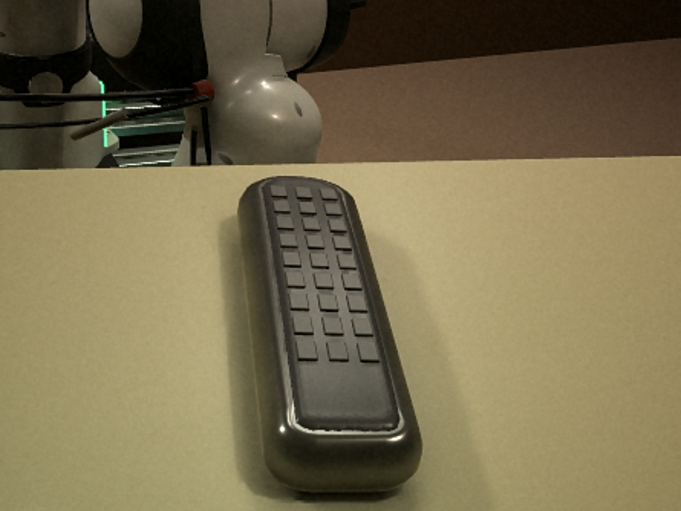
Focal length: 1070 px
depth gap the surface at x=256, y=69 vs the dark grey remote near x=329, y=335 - 19.4 inches
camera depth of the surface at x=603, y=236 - 17.4 inches
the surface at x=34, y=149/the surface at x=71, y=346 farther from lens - The surface at x=34, y=149
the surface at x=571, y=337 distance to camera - 14.9 inches
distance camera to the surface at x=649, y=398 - 13.9 inches
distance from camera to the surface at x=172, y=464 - 11.8 inches
